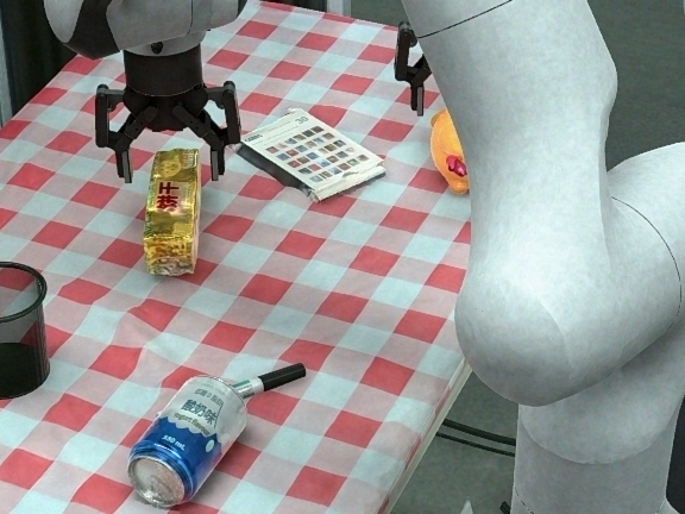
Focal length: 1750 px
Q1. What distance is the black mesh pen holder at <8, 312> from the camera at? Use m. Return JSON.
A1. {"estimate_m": 1.63}

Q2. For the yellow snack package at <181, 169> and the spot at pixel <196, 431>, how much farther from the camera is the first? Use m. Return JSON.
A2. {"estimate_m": 0.35}

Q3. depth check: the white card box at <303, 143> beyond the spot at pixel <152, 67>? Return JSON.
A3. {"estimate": true}

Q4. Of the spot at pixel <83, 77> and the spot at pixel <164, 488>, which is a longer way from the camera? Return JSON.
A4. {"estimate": "spot at pixel <83, 77>"}

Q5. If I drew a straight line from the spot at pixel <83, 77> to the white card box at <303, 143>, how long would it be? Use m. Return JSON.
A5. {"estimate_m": 0.31}

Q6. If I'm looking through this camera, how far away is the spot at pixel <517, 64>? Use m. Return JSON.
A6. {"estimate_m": 1.09}

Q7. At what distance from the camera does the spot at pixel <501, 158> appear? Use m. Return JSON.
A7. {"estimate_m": 1.11}

